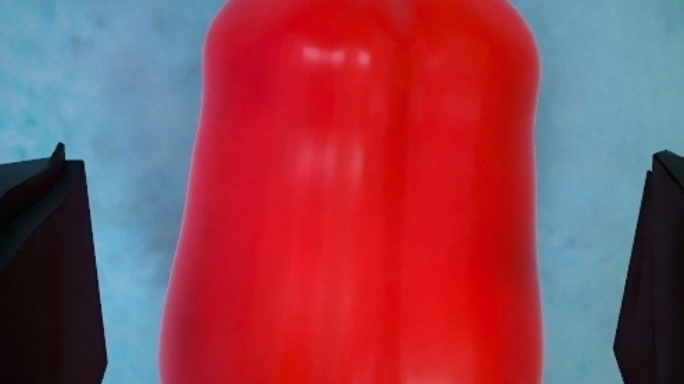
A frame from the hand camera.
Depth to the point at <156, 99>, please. 12.5 cm
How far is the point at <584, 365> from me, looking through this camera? 14.1 cm
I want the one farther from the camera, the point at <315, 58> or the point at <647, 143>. The point at <647, 143>
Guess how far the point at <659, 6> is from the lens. 12.3 cm
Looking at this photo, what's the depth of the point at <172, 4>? 12.1 cm
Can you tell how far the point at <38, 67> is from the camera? 12.2 cm
